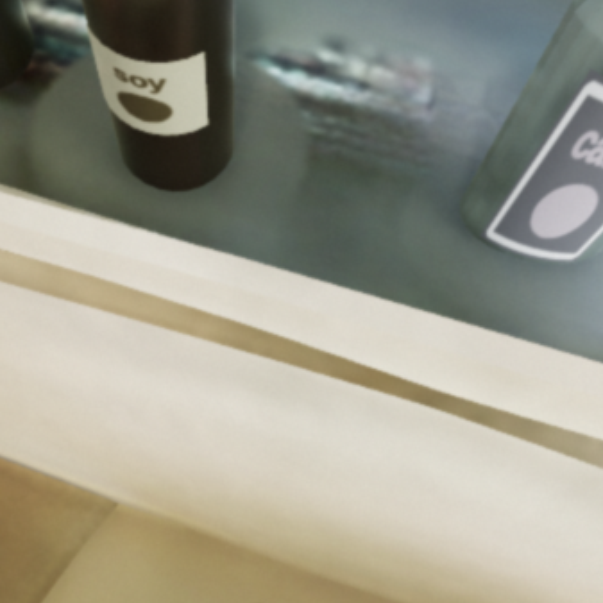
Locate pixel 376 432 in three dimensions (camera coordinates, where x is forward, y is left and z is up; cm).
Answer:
(7.3, -0.8, -1.5)

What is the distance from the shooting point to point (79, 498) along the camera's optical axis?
0.741 ft

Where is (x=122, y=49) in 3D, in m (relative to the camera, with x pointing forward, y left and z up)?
(0.253, 0.067, 0.091)

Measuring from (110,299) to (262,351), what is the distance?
1.5cm

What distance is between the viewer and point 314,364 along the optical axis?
2.38 inches

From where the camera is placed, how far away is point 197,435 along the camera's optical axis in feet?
0.318

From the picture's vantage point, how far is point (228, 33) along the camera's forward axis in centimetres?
26.8

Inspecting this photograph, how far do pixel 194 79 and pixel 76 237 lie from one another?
8.89 inches

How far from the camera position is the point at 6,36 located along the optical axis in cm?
32.9

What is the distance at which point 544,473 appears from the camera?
6.7cm

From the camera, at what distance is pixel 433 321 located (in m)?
0.054

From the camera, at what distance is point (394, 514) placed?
99 millimetres

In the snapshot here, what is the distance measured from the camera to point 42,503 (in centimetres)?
22.0

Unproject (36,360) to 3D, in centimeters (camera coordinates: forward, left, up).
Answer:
(9.0, 3.8, -0.9)
